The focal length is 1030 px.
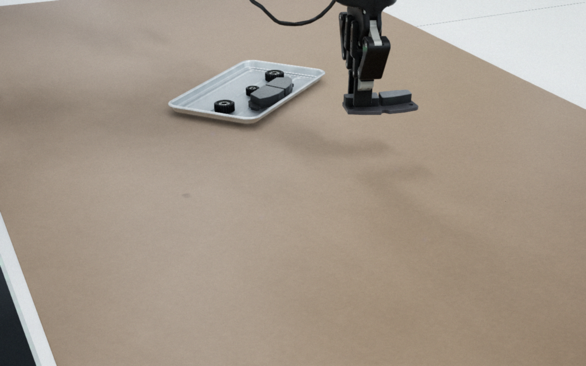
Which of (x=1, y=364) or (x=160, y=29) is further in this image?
(x=1, y=364)

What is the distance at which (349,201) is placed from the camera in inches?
46.00

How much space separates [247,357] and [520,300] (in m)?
0.267

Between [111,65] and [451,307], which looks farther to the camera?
[111,65]

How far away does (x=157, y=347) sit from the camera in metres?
0.897

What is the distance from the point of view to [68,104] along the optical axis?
4.866 ft

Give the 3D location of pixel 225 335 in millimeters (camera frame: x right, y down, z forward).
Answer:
(-59, 135, 913)

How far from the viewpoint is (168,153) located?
130.5cm

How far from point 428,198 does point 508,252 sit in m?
0.148

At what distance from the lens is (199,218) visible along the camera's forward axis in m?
1.132

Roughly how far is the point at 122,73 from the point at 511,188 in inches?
27.10

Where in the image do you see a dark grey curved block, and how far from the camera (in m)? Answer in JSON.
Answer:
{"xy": [404, 102], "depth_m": 1.267}

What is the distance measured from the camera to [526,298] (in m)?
0.966

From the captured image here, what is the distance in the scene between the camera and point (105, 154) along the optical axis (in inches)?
51.36

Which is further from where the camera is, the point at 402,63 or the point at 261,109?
the point at 402,63

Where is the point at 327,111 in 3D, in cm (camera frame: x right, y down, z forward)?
(4.8, -9.9, 144.2)

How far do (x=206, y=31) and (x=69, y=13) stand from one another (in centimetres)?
30.7

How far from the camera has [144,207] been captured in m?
1.160
